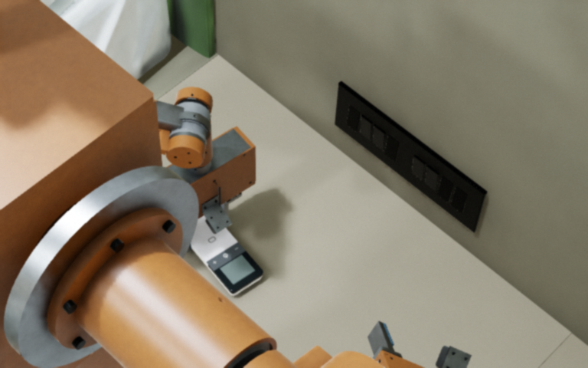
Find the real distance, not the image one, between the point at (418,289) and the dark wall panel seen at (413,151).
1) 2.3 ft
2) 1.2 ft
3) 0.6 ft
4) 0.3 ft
3
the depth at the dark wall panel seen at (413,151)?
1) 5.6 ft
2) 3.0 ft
1
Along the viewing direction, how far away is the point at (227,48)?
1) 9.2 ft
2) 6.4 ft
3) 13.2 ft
2
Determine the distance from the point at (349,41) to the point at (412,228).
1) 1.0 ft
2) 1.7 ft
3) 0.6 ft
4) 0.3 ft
1
